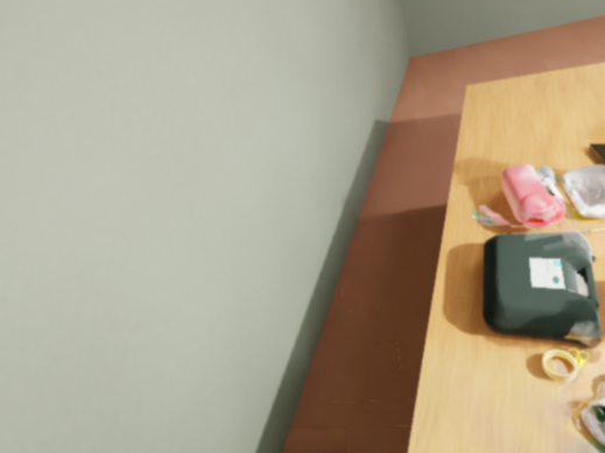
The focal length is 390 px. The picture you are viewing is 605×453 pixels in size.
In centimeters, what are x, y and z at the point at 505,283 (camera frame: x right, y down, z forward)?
(77.7, 20.0, 141.8)

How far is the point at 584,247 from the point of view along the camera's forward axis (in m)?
1.429

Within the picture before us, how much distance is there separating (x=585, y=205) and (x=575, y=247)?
0.279m

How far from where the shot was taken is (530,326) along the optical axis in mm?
1343

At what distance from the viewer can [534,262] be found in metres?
1.432

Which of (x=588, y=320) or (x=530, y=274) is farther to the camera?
(x=530, y=274)

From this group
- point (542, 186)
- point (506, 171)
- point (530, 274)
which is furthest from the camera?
point (506, 171)

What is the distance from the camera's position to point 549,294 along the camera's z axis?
4.401 feet

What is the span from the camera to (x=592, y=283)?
1376mm

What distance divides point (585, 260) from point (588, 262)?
0.60 inches

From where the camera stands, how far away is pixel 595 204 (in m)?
1.574

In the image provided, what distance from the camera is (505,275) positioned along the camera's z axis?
1438 millimetres

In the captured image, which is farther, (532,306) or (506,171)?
(506,171)

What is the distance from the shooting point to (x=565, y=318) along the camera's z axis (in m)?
1.290

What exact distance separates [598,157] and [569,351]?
0.943 m

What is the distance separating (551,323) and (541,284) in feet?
0.424

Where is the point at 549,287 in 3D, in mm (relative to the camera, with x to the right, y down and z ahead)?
(882, 201, 1356)

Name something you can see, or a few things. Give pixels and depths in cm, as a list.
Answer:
- dark rounded case (527, 295): 136.4 cm
- plastic wrapped package (600, 198): 157.2 cm
